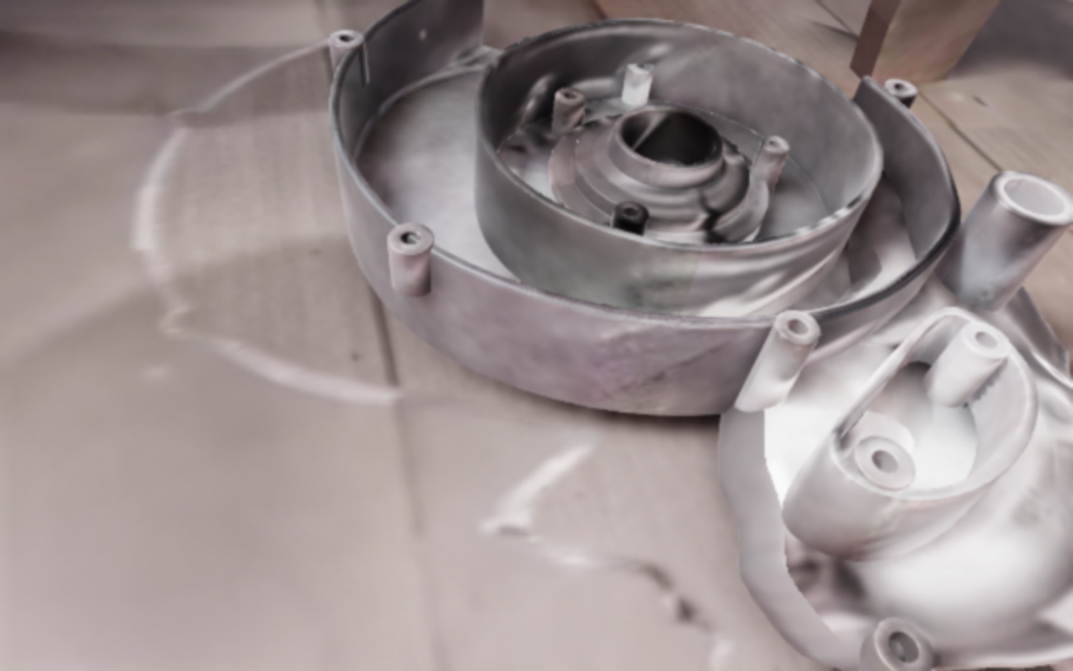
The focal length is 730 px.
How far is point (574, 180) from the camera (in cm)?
31.8
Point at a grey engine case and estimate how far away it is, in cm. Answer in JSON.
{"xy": [765, 180], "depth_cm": 33.1}
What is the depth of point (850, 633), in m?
0.205
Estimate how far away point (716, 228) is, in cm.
30.5
